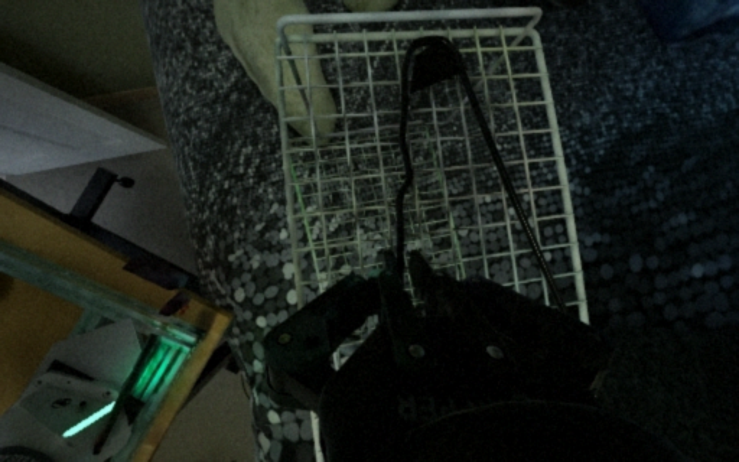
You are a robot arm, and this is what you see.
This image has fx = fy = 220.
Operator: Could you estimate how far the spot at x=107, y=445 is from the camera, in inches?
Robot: Roughly 17.0 inches.
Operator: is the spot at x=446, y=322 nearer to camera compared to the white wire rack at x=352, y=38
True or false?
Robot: True.
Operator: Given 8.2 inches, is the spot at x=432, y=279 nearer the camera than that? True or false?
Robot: True.
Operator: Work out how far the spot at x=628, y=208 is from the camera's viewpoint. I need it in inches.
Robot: Roughly 23.0 inches.
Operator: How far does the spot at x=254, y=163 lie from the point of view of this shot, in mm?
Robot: Roughly 522 millimeters.
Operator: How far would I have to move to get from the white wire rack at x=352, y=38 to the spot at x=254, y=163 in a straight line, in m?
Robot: Roughly 0.420 meters.
